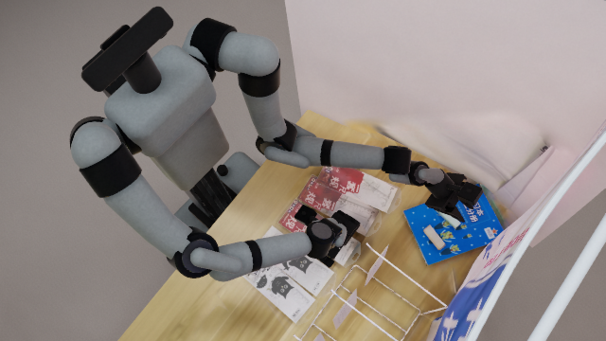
- camera range to the red white ruler packet @ <334, 177>: 1.57 meters
- range offset the spot at pixel <218, 150> behind the spot at pixel <261, 53>: 0.31 meters
- farther one between the spot at pixel <104, 230> and the white owl ruler packet @ <273, 276>: the spot at pixel <104, 230>
- distance from camera to the spot at pixel <129, 261>: 2.30 meters
- the spot at pixel <224, 98> depth value: 2.54 meters
- the spot at pixel <248, 158>–the white owl ruler packet @ <273, 276> distance: 0.82 meters
- depth of the spot at pixel <330, 154>: 1.31 meters
